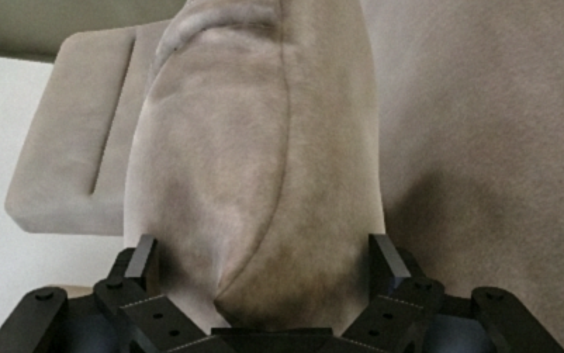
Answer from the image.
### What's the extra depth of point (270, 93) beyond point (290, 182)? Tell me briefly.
The range offset of point (270, 93) beyond point (290, 182) is 0.027 metres.

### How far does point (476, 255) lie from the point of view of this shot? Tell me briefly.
The estimated depth of point (476, 255) from the camera is 0.316 metres.

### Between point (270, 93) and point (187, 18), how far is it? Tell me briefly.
The segment joining point (187, 18) and point (270, 93) has a length of 0.068 metres.

